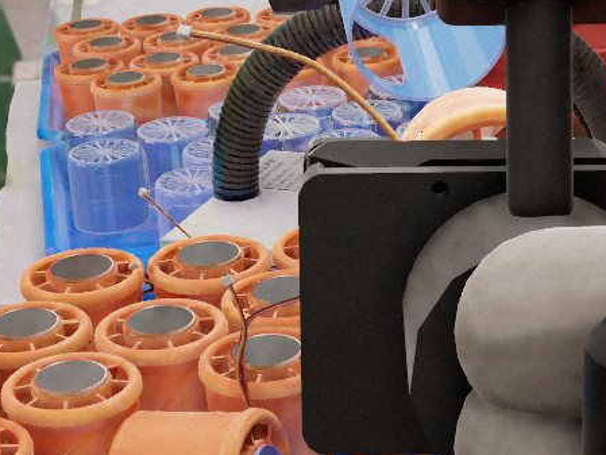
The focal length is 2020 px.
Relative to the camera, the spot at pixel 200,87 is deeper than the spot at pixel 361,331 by 114.8cm.
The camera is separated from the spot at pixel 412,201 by 44.1cm.
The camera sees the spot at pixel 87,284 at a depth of 91.7cm.
